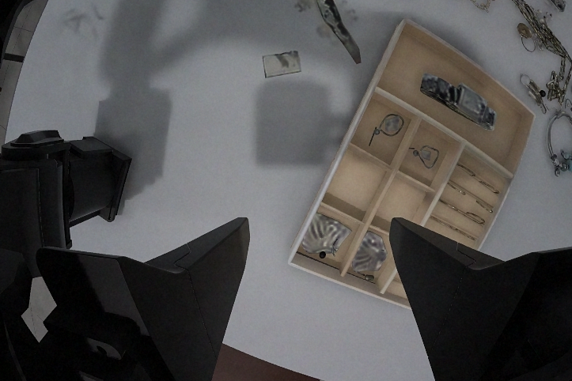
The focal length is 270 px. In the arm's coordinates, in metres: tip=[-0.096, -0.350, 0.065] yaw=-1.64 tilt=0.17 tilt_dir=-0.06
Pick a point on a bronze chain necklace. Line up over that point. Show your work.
Bronze chain necklace: pixel (552, 88)
Where the gripper would land: (313, 185)
Offset right in the image ~ 0.265 m
Offset up in the image ~ 0.117 m
Image right, in the arm's axes = (cos(yaw), sin(yaw)) = (cos(-1.64), sin(-1.64)) = (-0.069, -0.998)
Image up, in the arm's axes = (-sin(yaw), cos(yaw)) = (0.998, -0.069)
Move = offset right * image right + offset up * image up = 0.265 * (-0.069, -0.998) + 0.117 * (0.998, -0.069) = (0.098, -0.273) m
Target = tip + move = (-0.096, -0.350) + (0.098, -0.273) = (0.002, -0.623) m
Length of the move = sqrt(0.098**2 + (-0.273)**2) = 0.290 m
Lined up before the move (within 0.02 m)? 0.290 >= 0.02, so no
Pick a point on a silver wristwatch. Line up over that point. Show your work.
Silver wristwatch: pixel (457, 100)
Where the gripper would land: (313, 185)
Offset right in the image ~ 0.118 m
Offset up in the image ~ 0.075 m
Image right, in the arm's axes = (cos(yaw), sin(yaw)) = (cos(-1.64), sin(-1.64)) = (-0.069, -0.998)
Image up, in the arm's axes = (-sin(yaw), cos(yaw)) = (0.998, -0.069)
Move = offset right * image right + offset up * image up = 0.118 * (-0.069, -0.998) + 0.075 * (0.998, -0.069) = (0.067, -0.123) m
Target = tip + move = (-0.096, -0.350) + (0.067, -0.123) = (-0.029, -0.473) m
Length of the move = sqrt(0.067**2 + (-0.123)**2) = 0.140 m
Lined up before the move (within 0.02 m)? 0.140 >= 0.02, so no
